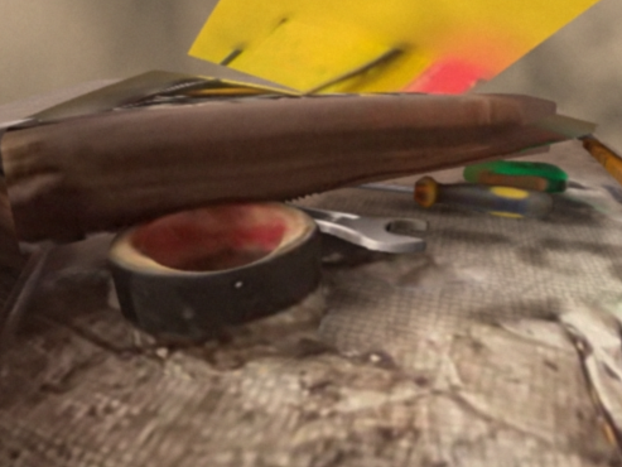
(1) the depth at the silver wrench @ (361, 226)? Tell me briefly.
Solution: Somewhere near 17.5 cm.
(2) Does the surface at (249, 133) sit beyond the 20 cm mark from the camera? Yes or no?
Solution: No
(3) Can you tell how far the surface at (136, 154) is from the camera? Answer in a sentence.
Solution: It's 12.5 cm away.
(4) Please report the distance between the lens and the surface at (232, 283). Answer in a sentence.
Solution: That's 9.8 cm.
(5) Give the depth of the surface at (319, 52) relative to the camera. Answer in a sentence.
Solution: That's 25.7 cm.
(6) how far away is the surface at (371, 76) from the camera in this shot
Tell me briefly.
Solution: 24.5 cm, roughly.
(7) From the camera, how far is the surface at (141, 307)? Answer in a sentence.
Solution: That's 9.9 cm.
(8) What's the range from the camera to the surface at (206, 348)? Tell me briefly.
Solution: 10.0 cm.
